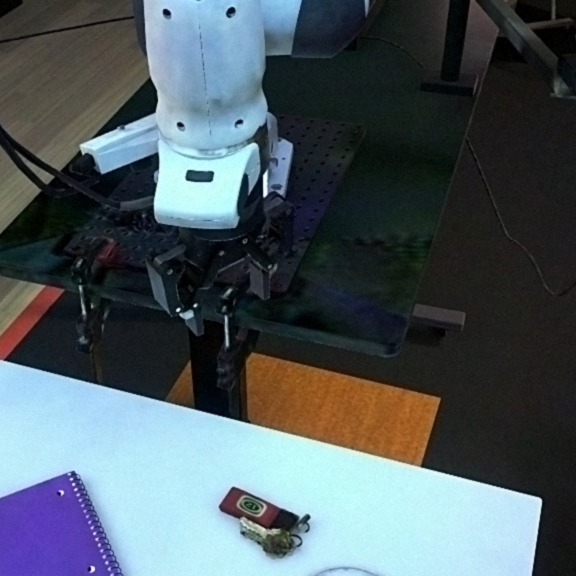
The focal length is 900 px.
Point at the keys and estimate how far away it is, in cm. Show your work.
Location: (252, 507)
Opposite edges: (222, 511), (302, 541)
Span in pixels = sqrt((302 - 222)^2 + (541 - 511)^2) = 85 px
Actual span ≈ 9.4 cm
Distance from the camera = focal length * actual span / span in pixels = 900 * 9.4 / 85 = 99.5 cm
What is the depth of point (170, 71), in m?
0.63
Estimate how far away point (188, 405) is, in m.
2.11
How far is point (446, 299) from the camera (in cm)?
239.5
